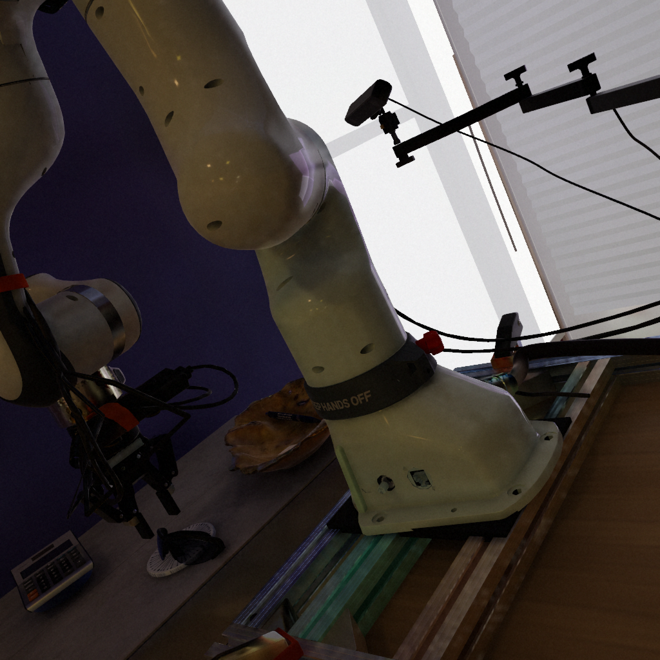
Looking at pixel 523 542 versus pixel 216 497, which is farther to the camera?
pixel 216 497

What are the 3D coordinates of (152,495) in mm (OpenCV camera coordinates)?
(-318, 297, 1177)

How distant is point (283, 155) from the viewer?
0.498 m

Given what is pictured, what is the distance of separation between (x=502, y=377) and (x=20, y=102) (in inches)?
21.60

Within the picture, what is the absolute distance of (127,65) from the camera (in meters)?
0.552

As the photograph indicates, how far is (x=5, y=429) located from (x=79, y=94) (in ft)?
2.165

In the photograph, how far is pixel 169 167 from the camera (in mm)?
1411

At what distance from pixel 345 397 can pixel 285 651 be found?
0.705 feet

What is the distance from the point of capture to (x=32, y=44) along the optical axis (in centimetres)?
65.4

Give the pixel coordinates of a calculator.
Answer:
(73, 555)

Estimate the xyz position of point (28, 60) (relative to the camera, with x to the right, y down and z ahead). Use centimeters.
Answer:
(-29.4, -26.4, 64.3)

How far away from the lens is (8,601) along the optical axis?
1.038 m

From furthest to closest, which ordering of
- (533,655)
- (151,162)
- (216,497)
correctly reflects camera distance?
1. (151,162)
2. (216,497)
3. (533,655)

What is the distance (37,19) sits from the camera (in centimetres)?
125.8

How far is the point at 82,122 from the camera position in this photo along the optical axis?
1.291m

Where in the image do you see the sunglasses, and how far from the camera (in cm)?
(211,548), 86.0 cm

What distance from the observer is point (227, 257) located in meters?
1.482

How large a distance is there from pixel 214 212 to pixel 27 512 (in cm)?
86.4

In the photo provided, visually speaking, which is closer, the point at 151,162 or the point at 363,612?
the point at 363,612
